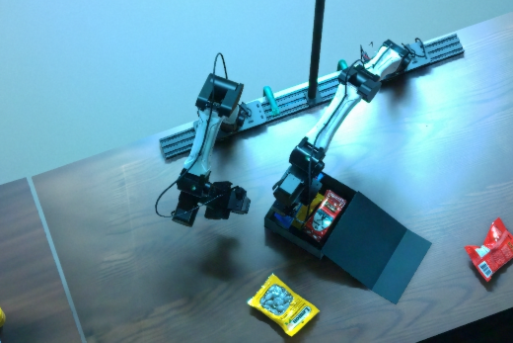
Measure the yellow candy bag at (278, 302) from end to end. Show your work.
Physical size ≈ 15.6 cm
Opposite edges: (260, 288), (306, 324)
Size in pixels = √((306 − 260)² + (324 − 288)²) = 58 px
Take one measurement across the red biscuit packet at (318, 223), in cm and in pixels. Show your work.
Physical size ≈ 14.7 cm
Opposite edges: (308, 240), (338, 195)
Size in pixels = √((338 − 308)² + (240 − 195)²) = 54 px
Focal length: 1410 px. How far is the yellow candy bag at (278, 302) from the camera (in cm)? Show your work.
Distance from the camera = focal length × physical size / size in pixels = 1410 × 15.6 / 58 = 379.2 cm
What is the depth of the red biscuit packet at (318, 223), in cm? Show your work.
Distance from the camera = focal length × physical size / size in pixels = 1410 × 14.7 / 54 = 383.8 cm
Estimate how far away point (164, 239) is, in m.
3.886
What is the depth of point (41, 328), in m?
3.811
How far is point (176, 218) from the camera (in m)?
3.649
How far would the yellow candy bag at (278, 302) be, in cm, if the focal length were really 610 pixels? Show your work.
Distance from the camera = focal length × physical size / size in pixels = 610 × 15.6 / 58 = 164.1 cm
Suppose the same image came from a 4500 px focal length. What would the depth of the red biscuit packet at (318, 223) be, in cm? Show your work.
Distance from the camera = focal length × physical size / size in pixels = 4500 × 14.7 / 54 = 1225.0 cm
